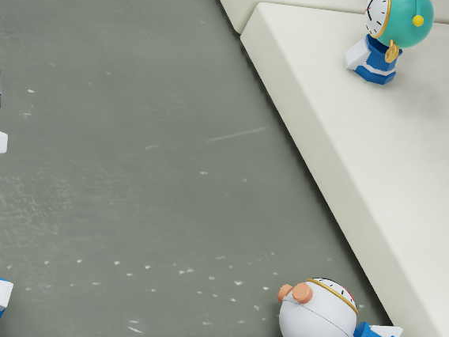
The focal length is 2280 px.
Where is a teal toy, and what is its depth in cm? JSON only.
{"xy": [402, 17], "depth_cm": 98.6}
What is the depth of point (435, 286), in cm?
90.6
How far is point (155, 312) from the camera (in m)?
0.866
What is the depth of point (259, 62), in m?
1.015
